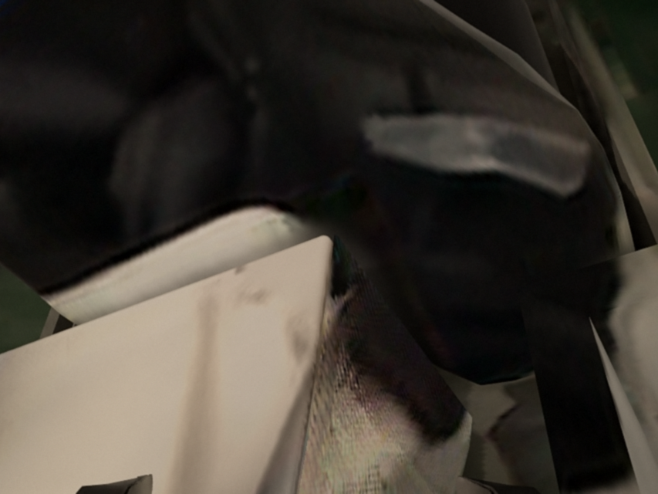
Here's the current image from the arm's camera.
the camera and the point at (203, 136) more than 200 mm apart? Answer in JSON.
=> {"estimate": true}
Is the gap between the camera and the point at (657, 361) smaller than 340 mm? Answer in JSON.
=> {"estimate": false}
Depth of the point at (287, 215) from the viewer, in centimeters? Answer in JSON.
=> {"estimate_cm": 55.5}
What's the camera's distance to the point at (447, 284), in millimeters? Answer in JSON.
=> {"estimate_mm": 517}
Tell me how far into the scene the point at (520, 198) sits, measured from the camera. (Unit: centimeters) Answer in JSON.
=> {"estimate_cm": 50.1}
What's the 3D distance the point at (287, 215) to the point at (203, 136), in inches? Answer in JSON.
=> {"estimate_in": 3.5}
